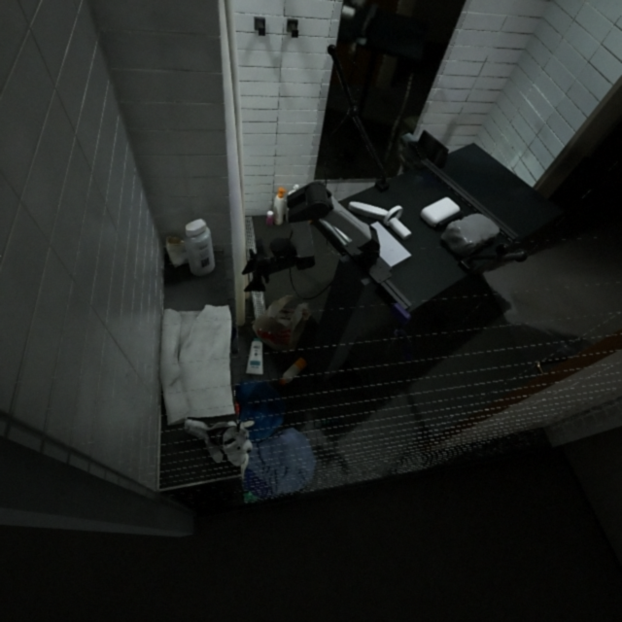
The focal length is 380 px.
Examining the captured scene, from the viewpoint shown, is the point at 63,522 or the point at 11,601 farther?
the point at 11,601

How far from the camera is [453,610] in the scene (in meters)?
1.764

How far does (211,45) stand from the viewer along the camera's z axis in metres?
0.832

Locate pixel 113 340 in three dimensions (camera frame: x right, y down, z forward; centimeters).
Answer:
(-37.5, 5.6, 71.5)

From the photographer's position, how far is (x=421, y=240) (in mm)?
1592

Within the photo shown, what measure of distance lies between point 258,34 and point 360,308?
139.7cm

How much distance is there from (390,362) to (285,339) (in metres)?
0.676

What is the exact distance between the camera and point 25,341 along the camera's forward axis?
16.37 inches

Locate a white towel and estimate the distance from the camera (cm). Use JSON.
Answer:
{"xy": [195, 348], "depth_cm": 116.4}

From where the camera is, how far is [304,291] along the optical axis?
247.7 cm

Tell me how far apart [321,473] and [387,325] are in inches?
39.33

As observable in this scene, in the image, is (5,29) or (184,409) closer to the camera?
(5,29)

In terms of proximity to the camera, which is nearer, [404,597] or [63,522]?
[63,522]

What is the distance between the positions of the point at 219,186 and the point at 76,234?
25.42 inches

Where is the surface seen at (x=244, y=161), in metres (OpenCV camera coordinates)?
(-0.417, -0.934, 2.361)

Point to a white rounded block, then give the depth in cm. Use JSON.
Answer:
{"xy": [440, 215], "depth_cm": 161.4}

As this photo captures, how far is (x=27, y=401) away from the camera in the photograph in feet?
1.348

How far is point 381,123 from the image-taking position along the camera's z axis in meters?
2.312

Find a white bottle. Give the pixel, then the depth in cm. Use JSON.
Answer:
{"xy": [198, 249], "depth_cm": 121.3}

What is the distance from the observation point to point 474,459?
6.726 feet
